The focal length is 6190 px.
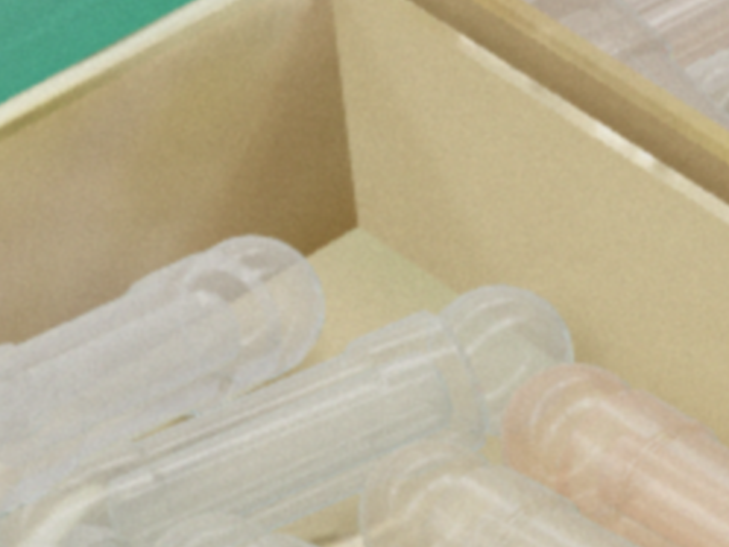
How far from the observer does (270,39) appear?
98.6 cm

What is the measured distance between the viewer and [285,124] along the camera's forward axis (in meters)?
0.996

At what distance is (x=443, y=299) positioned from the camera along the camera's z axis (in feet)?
3.270

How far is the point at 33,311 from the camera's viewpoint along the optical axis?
980mm

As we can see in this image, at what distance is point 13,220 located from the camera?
97.0 centimetres

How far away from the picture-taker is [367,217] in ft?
3.320

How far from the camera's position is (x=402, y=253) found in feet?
3.304

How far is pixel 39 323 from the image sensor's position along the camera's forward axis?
0.982 metres

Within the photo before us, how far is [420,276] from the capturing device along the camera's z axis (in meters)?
1.003
